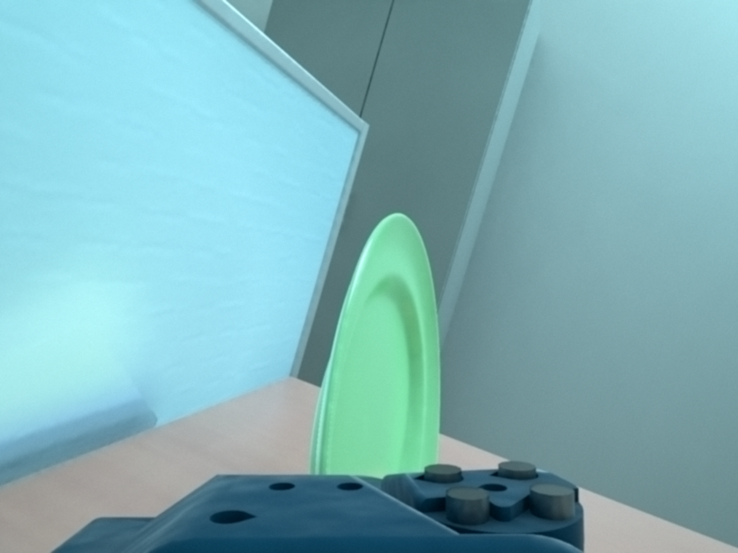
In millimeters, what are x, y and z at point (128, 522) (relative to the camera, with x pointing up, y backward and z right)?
(-34, -81, -33)

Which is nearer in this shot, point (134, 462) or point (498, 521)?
point (498, 521)

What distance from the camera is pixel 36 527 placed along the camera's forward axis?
13.55 inches

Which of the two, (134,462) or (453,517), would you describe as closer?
(453,517)

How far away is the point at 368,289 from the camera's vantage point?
0.649 feet

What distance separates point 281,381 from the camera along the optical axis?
0.765m

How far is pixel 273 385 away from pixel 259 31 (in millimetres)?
423

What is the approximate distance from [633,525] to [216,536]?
0.682 m

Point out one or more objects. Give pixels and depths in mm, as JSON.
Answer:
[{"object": "green plate", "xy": [392, 432], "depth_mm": 272}]

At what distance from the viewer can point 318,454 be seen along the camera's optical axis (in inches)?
5.23

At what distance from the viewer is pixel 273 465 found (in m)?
0.514

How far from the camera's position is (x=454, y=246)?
1.938 metres

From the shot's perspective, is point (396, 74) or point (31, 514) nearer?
point (31, 514)

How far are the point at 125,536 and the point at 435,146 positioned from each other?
195.4cm

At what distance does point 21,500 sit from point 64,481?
0.117ft

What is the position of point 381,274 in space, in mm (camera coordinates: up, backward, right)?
(1, -220, 5)

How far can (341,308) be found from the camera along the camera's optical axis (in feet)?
6.712

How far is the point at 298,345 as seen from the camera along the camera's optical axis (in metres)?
0.797
